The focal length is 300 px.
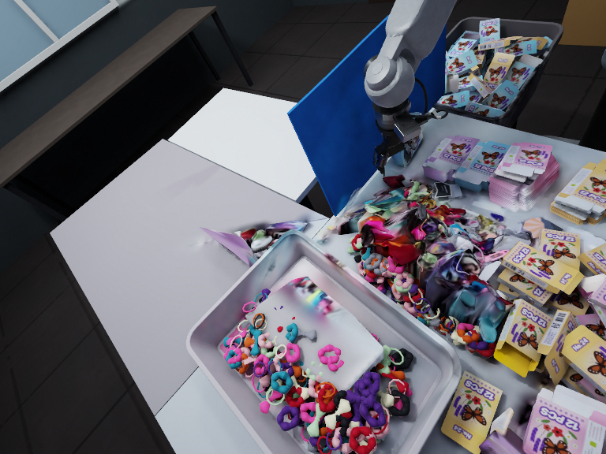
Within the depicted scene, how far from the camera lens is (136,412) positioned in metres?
1.601

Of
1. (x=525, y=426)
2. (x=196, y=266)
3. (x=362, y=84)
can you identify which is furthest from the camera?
(x=196, y=266)

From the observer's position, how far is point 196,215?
3.783 ft

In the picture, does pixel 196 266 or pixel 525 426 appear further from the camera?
pixel 196 266

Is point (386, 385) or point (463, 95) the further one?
point (463, 95)

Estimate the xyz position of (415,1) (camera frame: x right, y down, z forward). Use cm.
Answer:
(20.1, -40.4, 54.0)

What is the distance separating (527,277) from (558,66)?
2068 millimetres

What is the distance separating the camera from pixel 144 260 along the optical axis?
1.115 m

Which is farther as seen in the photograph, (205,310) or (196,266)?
(196,266)

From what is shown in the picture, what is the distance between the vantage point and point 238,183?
3.849 ft

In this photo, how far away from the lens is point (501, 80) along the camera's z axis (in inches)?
40.74

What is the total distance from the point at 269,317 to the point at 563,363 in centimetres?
57.9

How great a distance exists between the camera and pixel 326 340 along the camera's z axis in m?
0.660

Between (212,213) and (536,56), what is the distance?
132.6 cm

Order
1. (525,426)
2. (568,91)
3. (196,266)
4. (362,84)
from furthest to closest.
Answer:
(568,91) → (196,266) → (362,84) → (525,426)

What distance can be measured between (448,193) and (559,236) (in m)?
0.255

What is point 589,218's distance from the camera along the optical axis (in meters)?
0.667

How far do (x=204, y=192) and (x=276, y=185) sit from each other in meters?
0.325

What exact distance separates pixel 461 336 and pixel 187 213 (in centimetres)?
99.7

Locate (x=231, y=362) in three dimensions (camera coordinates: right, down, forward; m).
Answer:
(-0.169, 0.321, 0.715)

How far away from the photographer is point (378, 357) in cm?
61.2

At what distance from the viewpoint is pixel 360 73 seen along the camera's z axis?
0.721m

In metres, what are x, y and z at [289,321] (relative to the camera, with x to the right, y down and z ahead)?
(-0.033, 0.226, 0.718)
